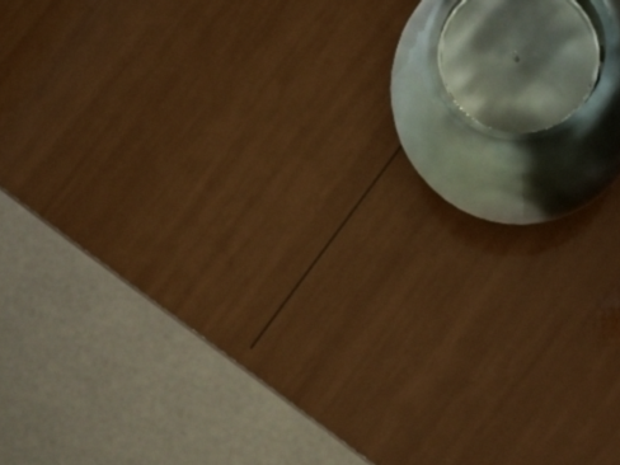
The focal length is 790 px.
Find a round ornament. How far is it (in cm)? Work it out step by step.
Location: (524, 65)
Endpoints: (438, 66), (598, 66)
Apparent size = 598 - 438 = 160 px
Physical size ≈ 3.6 cm
Depth = focal length * physical size / apparent size = 790 * 3.6 / 160 = 17.8 cm
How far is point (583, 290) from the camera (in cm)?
22.8
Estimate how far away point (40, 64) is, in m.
0.251
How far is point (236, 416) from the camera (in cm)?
104.8
